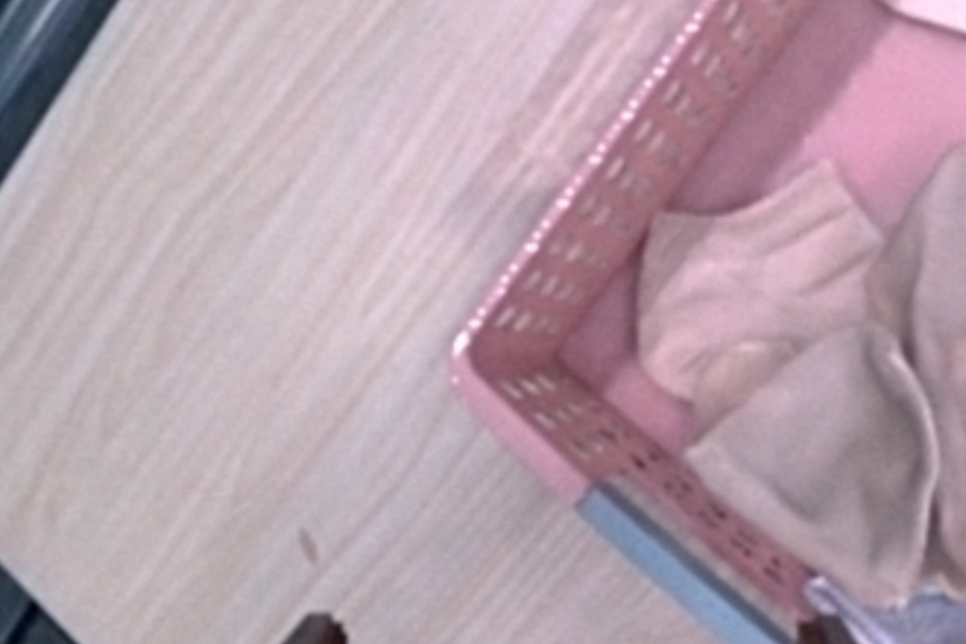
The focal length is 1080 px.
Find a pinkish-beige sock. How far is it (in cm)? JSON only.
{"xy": [759, 408], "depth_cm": 34.4}
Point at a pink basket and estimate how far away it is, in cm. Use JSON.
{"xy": [876, 77], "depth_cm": 38.8}
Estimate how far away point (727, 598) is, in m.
0.329
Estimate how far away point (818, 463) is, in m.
0.359
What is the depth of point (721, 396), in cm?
38.4
